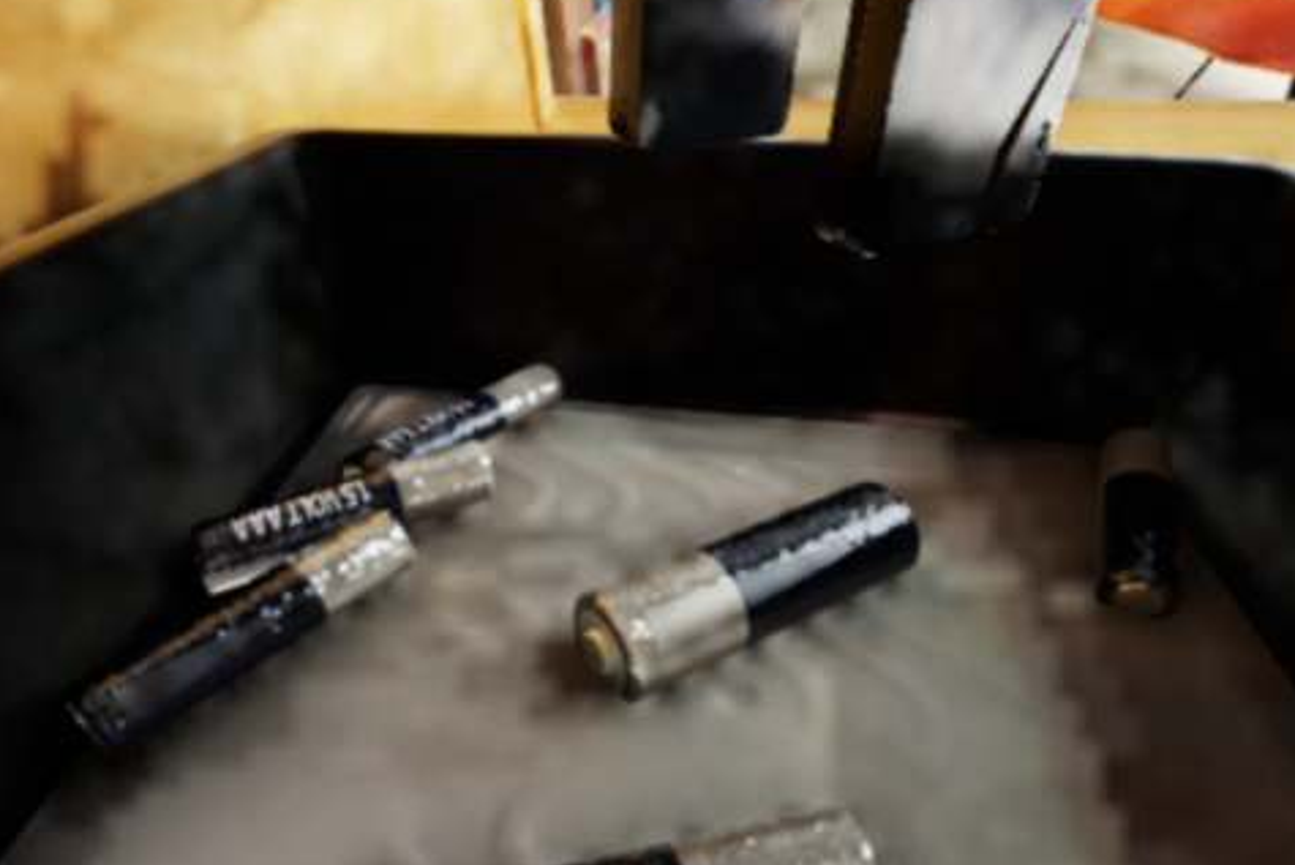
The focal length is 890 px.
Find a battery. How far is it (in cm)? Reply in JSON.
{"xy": [674, 598], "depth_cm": 10.5}
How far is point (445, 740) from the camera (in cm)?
9.9
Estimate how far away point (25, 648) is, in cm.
9.5
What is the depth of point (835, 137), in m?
0.074
